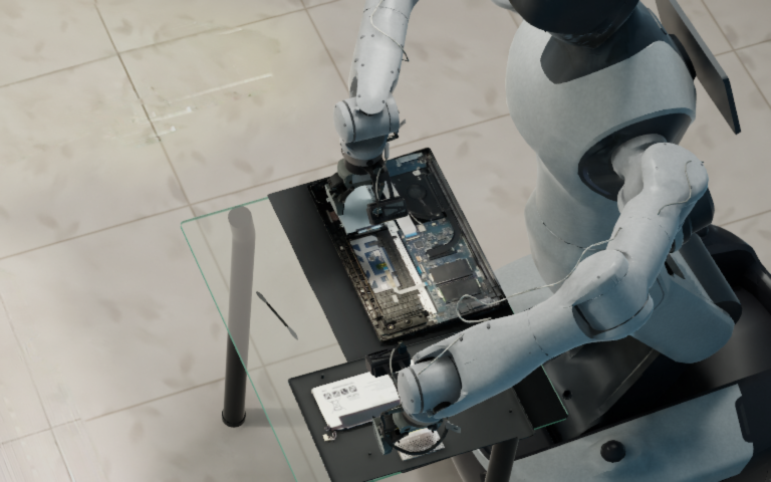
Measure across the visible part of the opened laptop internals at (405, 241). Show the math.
Real size ≈ 24.9 cm
Opposite edges: (346, 270), (464, 214)
Size in the image = √((464 - 346)² + (270 - 214)²) = 131 px
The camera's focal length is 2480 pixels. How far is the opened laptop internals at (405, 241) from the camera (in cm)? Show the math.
Depth = focal length · real size / size in the image = 2480 · 24.9 / 131 = 471.4 cm
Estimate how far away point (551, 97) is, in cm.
399.8
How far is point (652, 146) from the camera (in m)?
3.937
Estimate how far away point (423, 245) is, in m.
4.463
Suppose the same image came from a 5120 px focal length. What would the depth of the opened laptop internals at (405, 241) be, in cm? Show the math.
Depth = focal length · real size / size in the image = 5120 · 24.9 / 131 = 973.2 cm
